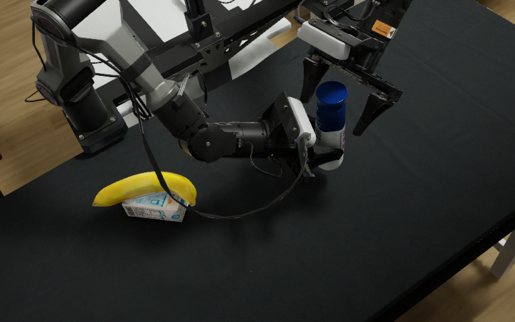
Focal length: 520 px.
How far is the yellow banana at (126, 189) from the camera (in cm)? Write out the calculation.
Real span ≈ 3.7 cm
Opposite edges: (124, 178), (129, 199)
Apparent span = √((129 - 124)² + (199 - 178)²) = 22 px
Distance from the camera = focal length × real span / apparent span = 520 × 3.7 / 22 = 87.5 cm
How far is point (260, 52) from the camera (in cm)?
134.6
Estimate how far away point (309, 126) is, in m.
0.74
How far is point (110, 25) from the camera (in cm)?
68.9
